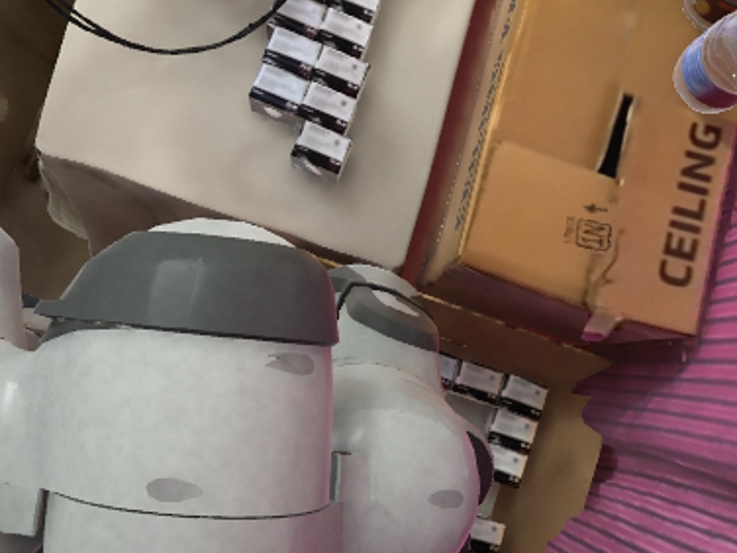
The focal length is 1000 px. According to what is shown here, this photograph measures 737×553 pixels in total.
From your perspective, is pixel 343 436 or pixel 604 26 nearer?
pixel 343 436

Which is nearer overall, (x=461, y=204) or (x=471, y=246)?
(x=471, y=246)

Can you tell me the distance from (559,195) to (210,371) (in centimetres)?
45.9

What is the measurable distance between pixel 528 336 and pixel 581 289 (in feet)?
0.63

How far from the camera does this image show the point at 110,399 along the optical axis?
367 mm

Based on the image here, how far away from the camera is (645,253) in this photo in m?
0.76

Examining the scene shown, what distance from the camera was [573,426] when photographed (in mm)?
1008

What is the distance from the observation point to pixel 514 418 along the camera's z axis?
111.2 centimetres

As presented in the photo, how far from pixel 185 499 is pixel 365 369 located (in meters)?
0.17

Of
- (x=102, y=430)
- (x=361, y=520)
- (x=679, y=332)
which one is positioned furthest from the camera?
(x=679, y=332)

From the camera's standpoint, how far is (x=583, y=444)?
0.97 m

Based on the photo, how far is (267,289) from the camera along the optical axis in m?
0.37

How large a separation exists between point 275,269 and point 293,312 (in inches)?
0.69

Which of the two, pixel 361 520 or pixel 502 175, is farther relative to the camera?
pixel 502 175

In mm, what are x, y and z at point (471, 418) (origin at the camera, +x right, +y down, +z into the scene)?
(120, 165, 1166)

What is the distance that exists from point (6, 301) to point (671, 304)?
0.47 m

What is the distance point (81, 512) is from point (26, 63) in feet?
5.15

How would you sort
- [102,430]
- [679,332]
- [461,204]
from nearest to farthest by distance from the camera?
[102,430], [679,332], [461,204]

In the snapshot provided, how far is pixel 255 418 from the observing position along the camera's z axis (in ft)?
1.20

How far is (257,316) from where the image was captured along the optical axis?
370 mm

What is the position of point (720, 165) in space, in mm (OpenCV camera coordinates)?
(274, -86, 765)

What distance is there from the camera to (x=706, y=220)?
76.0 centimetres

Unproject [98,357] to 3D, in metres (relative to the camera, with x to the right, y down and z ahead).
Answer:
(-0.099, 0.030, 0.374)
